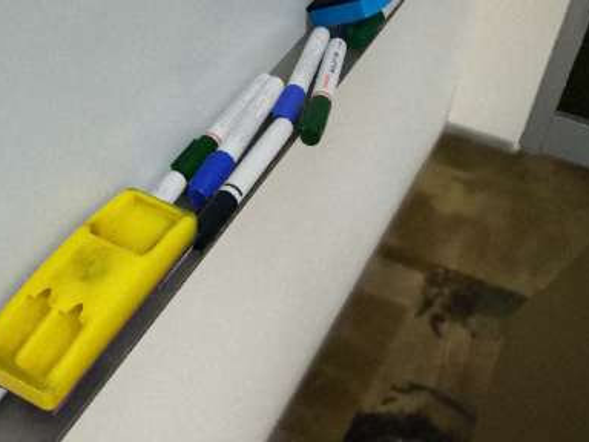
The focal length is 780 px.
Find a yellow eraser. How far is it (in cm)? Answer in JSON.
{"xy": [26, 362], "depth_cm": 39.7}
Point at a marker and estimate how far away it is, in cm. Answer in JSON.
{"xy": [332, 71], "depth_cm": 62.0}
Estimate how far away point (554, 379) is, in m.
1.42
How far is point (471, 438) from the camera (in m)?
1.33
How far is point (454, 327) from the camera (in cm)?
149.9
